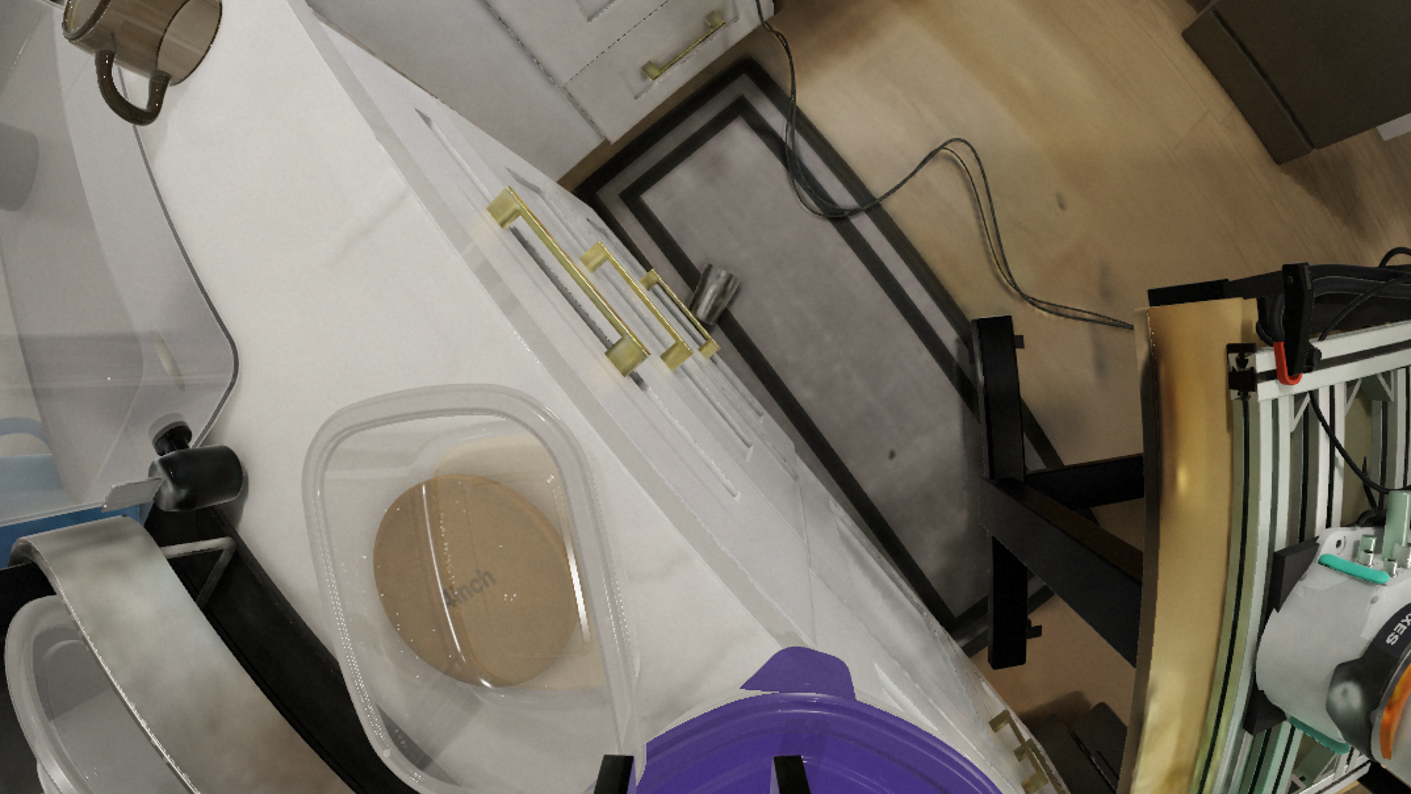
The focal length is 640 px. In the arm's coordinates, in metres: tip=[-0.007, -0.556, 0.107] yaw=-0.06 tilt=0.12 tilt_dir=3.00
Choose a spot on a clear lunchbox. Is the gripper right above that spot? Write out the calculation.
Clear lunchbox: pixel (422, 488)
Spot straight below the gripper: (732, 609)
Offset right in the image ~ -0.130 m
Offset up in the image ~ 0.048 m
Image right, in the arm's axes = (cos(yaw), sin(yaw)) = (cos(-0.06), sin(-0.06)) = (0.998, -0.060)
Image up, in the arm's axes = (-sin(yaw), cos(yaw)) = (0.060, 0.998)
Move = offset right * image right + offset up * image up = -0.130 * (0.998, -0.060) + 0.048 * (0.060, 0.998) = (-0.127, 0.056) m
Goal = tip + move = (-0.007, -0.556) + (-0.127, 0.056) = (-0.134, -0.500) m
Length of the move = sqrt((-0.127)**2 + 0.056**2) = 0.139 m
Lined up (within 0.02 m)? 0.139 >= 0.02, so no
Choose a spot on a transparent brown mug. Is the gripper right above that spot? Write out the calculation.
Transparent brown mug: pixel (149, 3)
Spot straight below the gripper: (732, 609)
Offset right in the image ~ -0.318 m
Offset up in the image ~ 0.300 m
Image right, in the arm's axes = (cos(yaw), sin(yaw)) = (cos(-0.06), sin(-0.06)) = (0.998, -0.060)
Image up, in the arm's axes = (-sin(yaw), cos(yaw)) = (0.060, 0.998)
Move = offset right * image right + offset up * image up = -0.318 * (0.998, -0.060) + 0.300 * (0.060, 0.998) = (-0.299, 0.318) m
Goal = tip + move = (-0.007, -0.556) + (-0.299, 0.318) = (-0.306, -0.238) m
Length of the move = sqrt((-0.299)**2 + 0.318**2) = 0.436 m
Lined up (within 0.02 m)? 0.436 >= 0.02, so no
